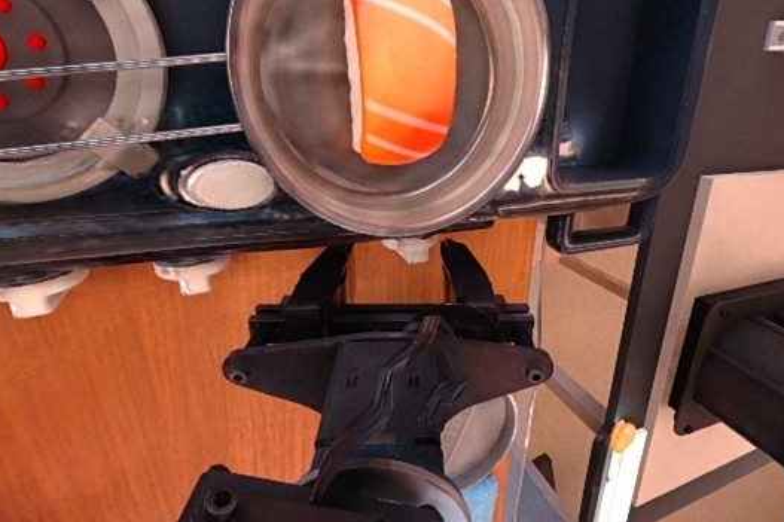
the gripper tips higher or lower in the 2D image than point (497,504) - higher
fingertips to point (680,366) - 30 cm
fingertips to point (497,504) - 25 cm
